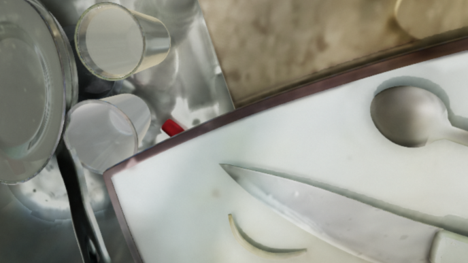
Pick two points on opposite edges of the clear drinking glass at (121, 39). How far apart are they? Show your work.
True size: about 6.8 cm
Edges: (107, 80), (132, 10)
Size in the image = sqrt((132 - 107)^2 + (80 - 10)^2) = 74 px
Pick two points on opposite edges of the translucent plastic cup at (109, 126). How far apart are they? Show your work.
True size: about 10.6 cm
Edges: (71, 150), (146, 104)
Size in the image = sqrt((146 - 71)^2 + (150 - 104)^2) = 88 px
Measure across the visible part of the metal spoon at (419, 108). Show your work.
True size: about 4.1 cm
Edges: (419, 87), (419, 147)
Size in the image = 147 - 87 = 60 px
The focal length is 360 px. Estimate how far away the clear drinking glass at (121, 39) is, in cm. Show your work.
Depth = focal length * true size / size in the image = 360 * 6.8 / 74 = 33.1 cm
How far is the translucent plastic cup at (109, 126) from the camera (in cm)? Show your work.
Depth = focal length * true size / size in the image = 360 * 10.6 / 88 = 43.4 cm
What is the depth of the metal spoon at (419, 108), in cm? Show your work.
Depth = focal length * true size / size in the image = 360 * 4.1 / 60 = 24.6 cm
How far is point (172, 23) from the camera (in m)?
0.433
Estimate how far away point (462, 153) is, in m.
0.257
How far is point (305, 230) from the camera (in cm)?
29.1
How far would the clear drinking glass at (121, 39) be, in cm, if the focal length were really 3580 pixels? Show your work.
Depth = focal length * true size / size in the image = 3580 * 6.8 / 74 = 329.0 cm
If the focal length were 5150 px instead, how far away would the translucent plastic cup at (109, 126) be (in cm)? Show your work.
Depth = focal length * true size / size in the image = 5150 * 10.6 / 88 = 620.3 cm
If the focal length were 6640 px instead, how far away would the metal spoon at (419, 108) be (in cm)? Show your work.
Depth = focal length * true size / size in the image = 6640 * 4.1 / 60 = 453.7 cm
